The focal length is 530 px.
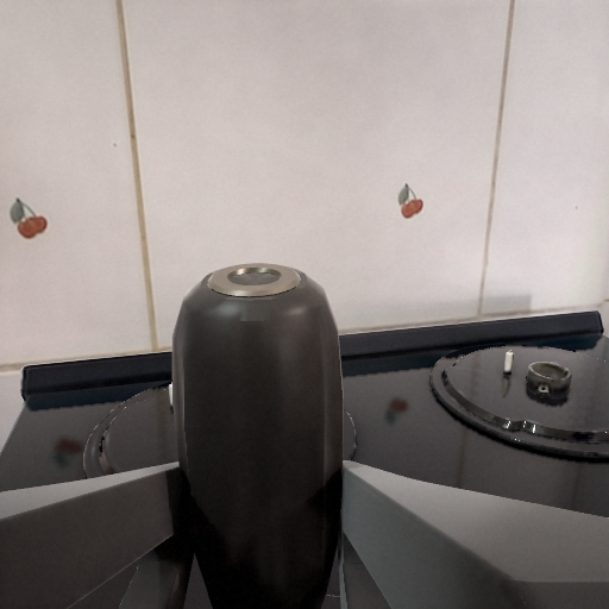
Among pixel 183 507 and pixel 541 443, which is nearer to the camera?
pixel 183 507

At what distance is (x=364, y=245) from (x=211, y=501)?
0.45m

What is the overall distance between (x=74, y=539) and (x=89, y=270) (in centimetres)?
44.2

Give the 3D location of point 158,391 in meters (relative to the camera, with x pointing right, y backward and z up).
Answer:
(-0.104, -0.378, -0.063)

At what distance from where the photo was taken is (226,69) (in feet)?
1.42

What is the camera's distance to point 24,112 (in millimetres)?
408

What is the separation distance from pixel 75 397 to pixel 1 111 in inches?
8.92

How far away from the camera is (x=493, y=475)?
0.29 m

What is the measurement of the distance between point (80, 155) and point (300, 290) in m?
0.42

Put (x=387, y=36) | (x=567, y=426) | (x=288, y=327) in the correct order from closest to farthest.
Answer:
(x=288, y=327) < (x=567, y=426) < (x=387, y=36)

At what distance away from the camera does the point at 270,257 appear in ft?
1.62

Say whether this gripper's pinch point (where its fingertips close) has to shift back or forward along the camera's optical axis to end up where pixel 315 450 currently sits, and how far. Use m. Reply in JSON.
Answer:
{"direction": "back", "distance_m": 0.024}

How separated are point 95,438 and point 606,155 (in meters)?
0.55

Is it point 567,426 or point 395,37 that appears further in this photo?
point 395,37

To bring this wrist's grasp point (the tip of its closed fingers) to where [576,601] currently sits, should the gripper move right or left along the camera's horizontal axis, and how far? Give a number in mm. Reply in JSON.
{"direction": "right", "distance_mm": 18}

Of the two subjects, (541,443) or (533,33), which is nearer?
(541,443)

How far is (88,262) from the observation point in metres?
0.45

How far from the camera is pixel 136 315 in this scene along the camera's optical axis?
0.48 metres

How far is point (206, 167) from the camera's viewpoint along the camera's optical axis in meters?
0.45

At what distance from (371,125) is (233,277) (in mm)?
437

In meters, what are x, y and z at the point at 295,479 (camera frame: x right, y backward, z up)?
(-0.001, -0.073, -0.024)

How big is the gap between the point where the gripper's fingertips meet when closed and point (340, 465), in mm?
21

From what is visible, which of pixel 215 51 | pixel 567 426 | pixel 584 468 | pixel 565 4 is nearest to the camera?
pixel 584 468

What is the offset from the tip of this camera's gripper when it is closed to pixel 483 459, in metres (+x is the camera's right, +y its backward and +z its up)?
(0.111, -0.212, -0.056)

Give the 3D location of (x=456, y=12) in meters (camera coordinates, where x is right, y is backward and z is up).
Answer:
(0.134, -0.465, 0.257)

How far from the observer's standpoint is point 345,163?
483mm

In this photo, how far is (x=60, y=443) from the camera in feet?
1.06
